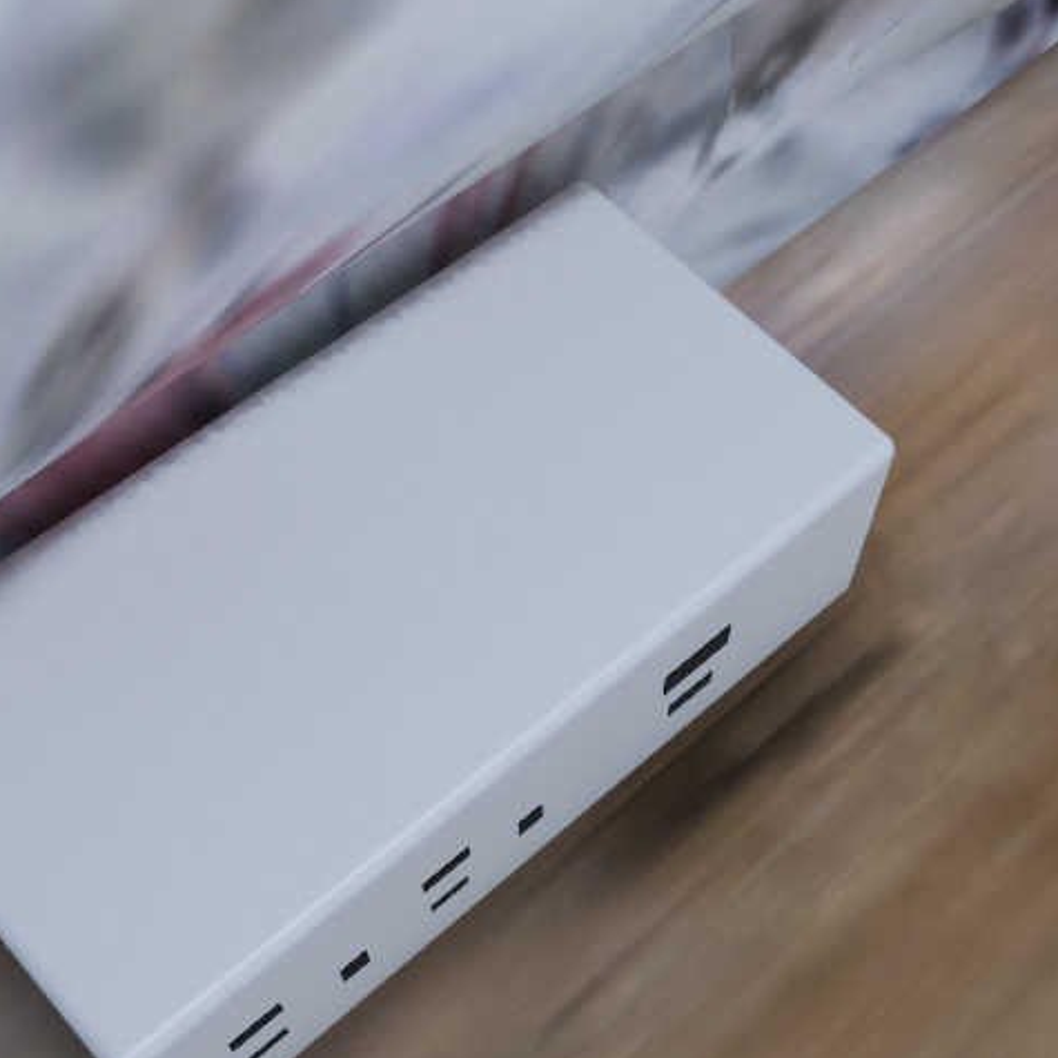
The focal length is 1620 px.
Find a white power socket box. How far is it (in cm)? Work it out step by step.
Position in the image: (326, 551)
Endpoints: (217, 419), (561, 831)
Size in the image = sqrt((561 - 217)^2 + (831 - 419)^2) = 537 px
Physical size: about 7.6 cm
Distance from the camera = focal length * physical size / size in the image = 1620 * 7.6 / 537 = 22.9 cm
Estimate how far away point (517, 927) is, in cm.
24.1
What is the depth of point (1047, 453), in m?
0.287
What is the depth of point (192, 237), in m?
0.132
